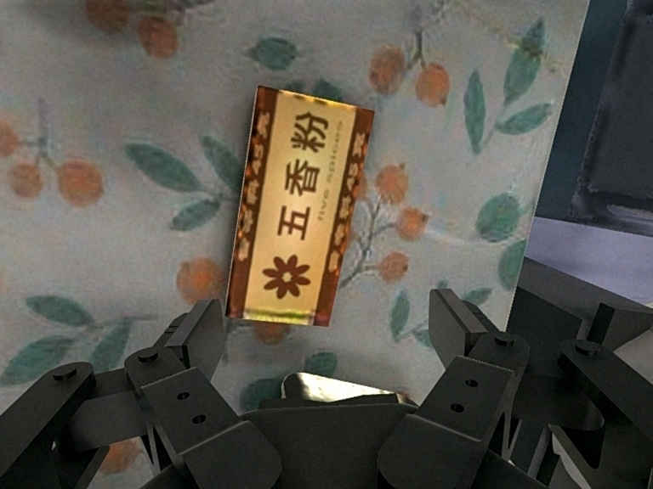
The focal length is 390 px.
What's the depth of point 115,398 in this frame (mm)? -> Approximately 99 millimeters.
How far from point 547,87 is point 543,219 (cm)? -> I get 49.6 centimeters.
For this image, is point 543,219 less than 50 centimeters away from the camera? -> no
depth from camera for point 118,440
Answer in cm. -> About 10.1 centimeters from the camera.
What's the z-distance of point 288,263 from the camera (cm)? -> Looks like 20.2 centimeters.
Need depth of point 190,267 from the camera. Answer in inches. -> 8.6 inches from the camera.
